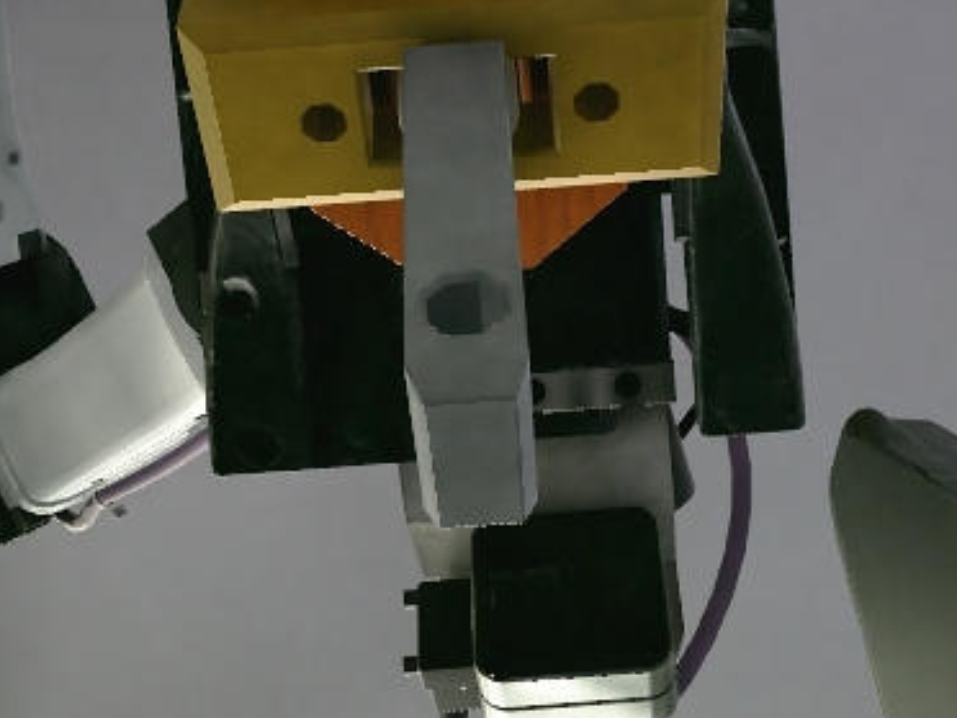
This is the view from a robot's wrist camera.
the point at [582, 135] distance along gripper axis: 59mm.
the point at [322, 135] horizontal side vs hand: Left.
end effector to the point at [322, 135] axial: 61mm.
the point at [582, 135] side-to-side offset from the fingertips: 22mm to the right.
jaw tip to the point at [351, 153] distance: 65mm.
